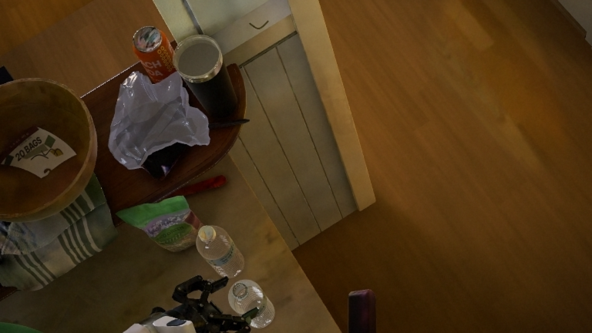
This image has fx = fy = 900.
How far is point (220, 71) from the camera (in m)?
1.599
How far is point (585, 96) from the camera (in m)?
2.746
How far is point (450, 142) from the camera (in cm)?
276.6
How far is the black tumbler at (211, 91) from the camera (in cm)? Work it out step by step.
Physical span ≈ 7.0 cm
Endpoints: (197, 98), (231, 82)
Apparent span = √((231 - 197)² + (98 - 82)²) = 38 px
Distance = focal length · physical span / apparent span = 900 · 7.0 / 38 = 165.8 cm
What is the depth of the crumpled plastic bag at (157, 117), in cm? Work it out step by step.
Physical span ≈ 17.8 cm
Endpoints: (112, 153), (187, 94)
Apparent span = √((187 - 112)² + (153 - 94)²) = 95 px
Distance = focal length · physical span / apparent span = 900 · 17.8 / 95 = 168.6 cm
